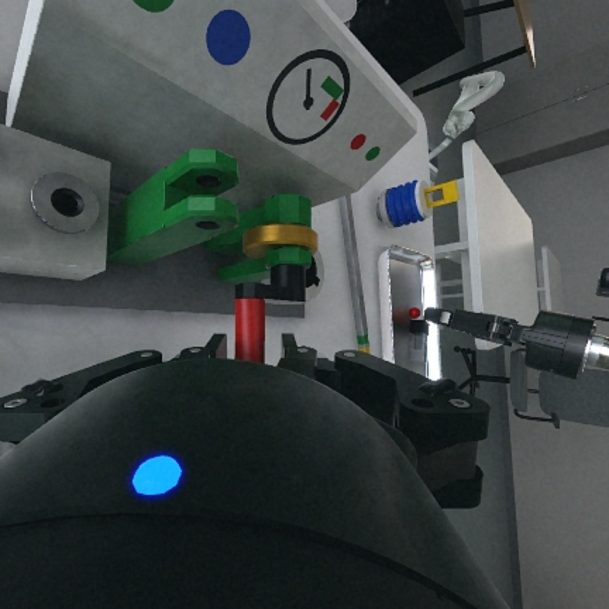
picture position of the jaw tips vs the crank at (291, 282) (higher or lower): lower
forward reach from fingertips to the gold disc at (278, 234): 0.9 centimeters
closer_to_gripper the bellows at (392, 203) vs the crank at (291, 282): the crank
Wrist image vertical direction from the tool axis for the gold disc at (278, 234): up
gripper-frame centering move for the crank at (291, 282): 2.1 centimeters right; 3.8 centimeters up
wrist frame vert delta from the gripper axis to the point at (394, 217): 10.6 centimeters up
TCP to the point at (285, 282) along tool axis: 1.1 centimeters
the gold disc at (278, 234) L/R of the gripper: right
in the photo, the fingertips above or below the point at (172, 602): above
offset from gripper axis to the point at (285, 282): 1.8 centimeters right; 3.8 centimeters up
